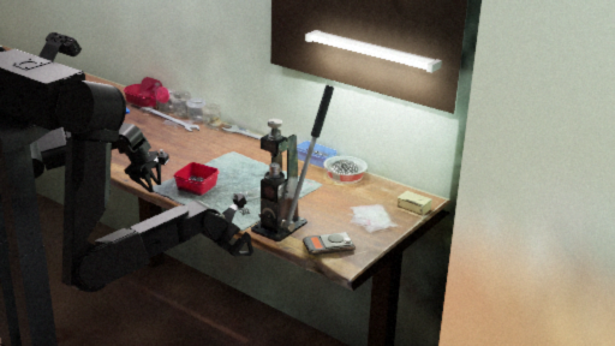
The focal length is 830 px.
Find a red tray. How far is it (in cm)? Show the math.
Position in the image: (184, 173)
Opposite edges: (175, 172), (216, 184)
Apparent size = √((216 − 175)² + (184 − 172)²) = 43 px
Physical size ≈ 13.7 cm
Distance = focal length × physical size / apparent size = 830 × 13.7 / 43 = 264.4 cm
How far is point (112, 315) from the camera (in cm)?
335.4
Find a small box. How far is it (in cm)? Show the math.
Position in the image: (415, 209)
Opposite edges: (397, 206), (431, 208)
Apparent size = √((431 − 397)² + (208 − 206)²) = 34 px
Physical size ≈ 10.6 cm
Distance = focal length × physical size / apparent size = 830 × 10.6 / 34 = 258.8 cm
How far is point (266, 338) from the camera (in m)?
3.252
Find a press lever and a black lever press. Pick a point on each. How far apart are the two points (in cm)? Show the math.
Press lever: at (316, 130), depth ≈ 242.6 cm
Black lever press: at (272, 142), depth ≈ 235.1 cm
Gap in the image plane ≈ 13.2 cm
Depth gap = 242.6 − 235.1 = 7.5 cm
Distance = √(gap in the image plane² + depth gap²) = √(13.2² + 7.5²) = 15.2 cm
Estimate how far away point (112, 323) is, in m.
3.305
